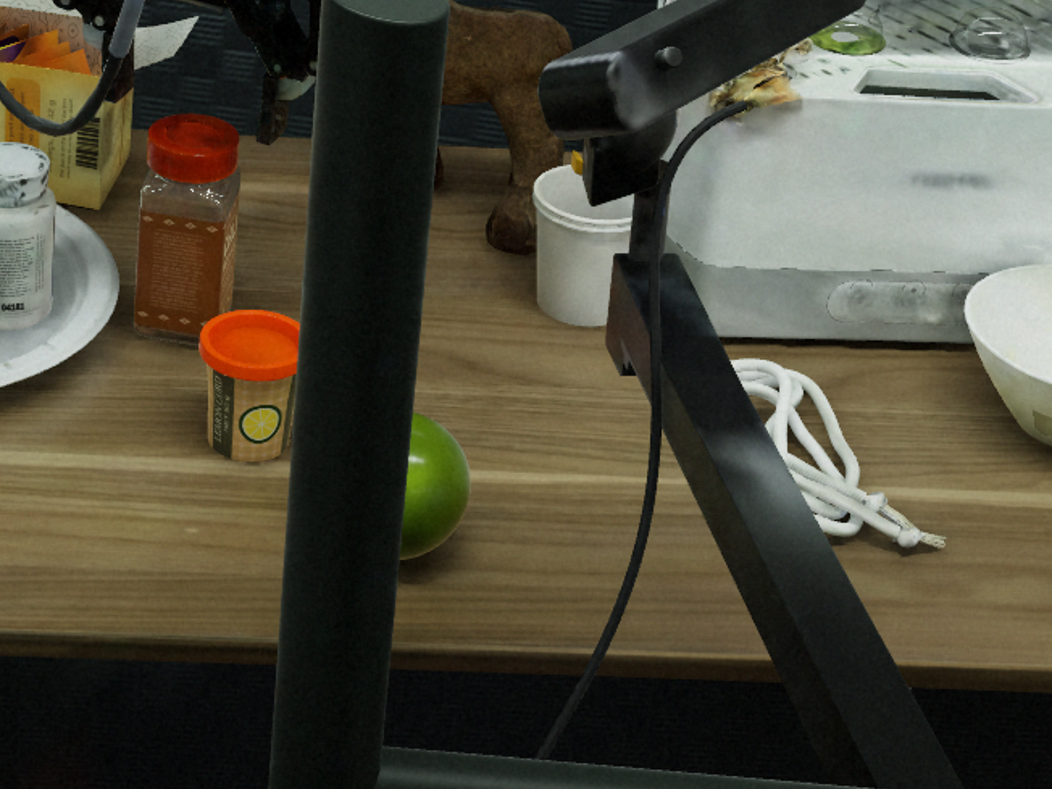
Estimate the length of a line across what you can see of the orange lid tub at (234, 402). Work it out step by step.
Real size ~ 3.8 cm
Edge pixels: (208, 411), (291, 420)
Size in the image = sqrt((291 - 208)**2 + (420 - 411)**2) = 83 px
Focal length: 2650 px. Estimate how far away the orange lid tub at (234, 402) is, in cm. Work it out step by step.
Depth = focal length * real size / size in the image = 2650 * 3.8 / 83 = 121.3 cm
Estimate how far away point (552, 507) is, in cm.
120.6
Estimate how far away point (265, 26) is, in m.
1.210
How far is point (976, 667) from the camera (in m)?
1.129
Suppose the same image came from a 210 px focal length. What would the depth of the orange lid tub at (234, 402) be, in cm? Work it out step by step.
Depth = focal length * real size / size in the image = 210 * 3.8 / 83 = 9.6 cm
